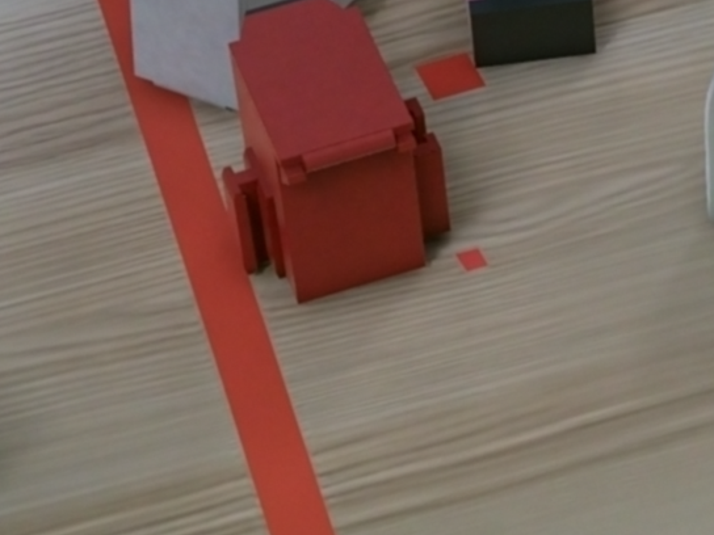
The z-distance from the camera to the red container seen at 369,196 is 1.29 meters.
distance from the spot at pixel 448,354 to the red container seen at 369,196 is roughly 0.06 meters
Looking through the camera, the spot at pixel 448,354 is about 1.29 meters away.
